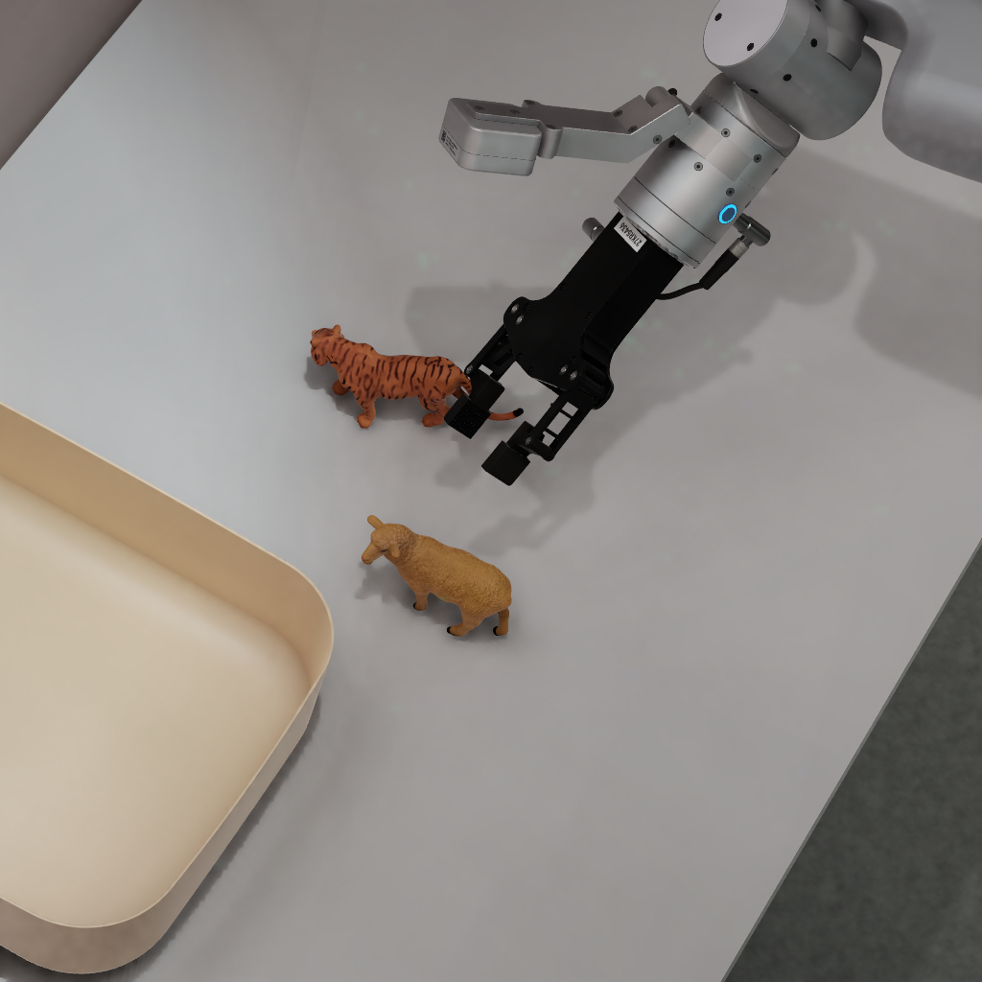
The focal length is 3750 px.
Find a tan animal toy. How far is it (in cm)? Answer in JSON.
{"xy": [452, 572], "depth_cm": 202.1}
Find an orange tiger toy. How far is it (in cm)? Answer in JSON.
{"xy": [360, 360], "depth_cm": 208.6}
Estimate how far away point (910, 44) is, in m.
1.93
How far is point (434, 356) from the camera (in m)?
2.10
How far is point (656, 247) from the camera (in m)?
1.98
